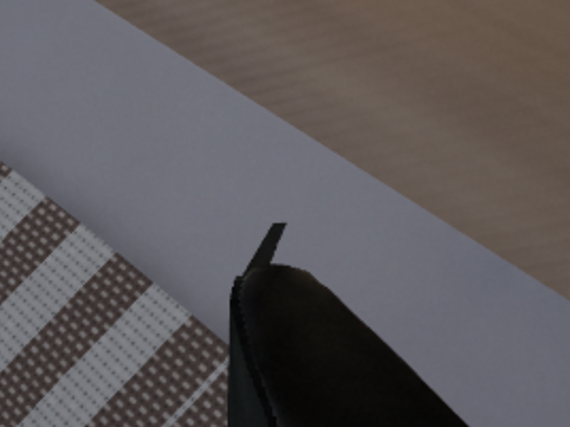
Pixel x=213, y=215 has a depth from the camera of 287 millimeters.
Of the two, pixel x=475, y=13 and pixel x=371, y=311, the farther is pixel x=475, y=13.
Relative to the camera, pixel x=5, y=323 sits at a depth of 285 millimeters.
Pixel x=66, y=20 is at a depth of 334 millimeters.
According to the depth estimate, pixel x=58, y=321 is 281 millimeters from the camera.
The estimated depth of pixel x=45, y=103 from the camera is 322 millimeters.
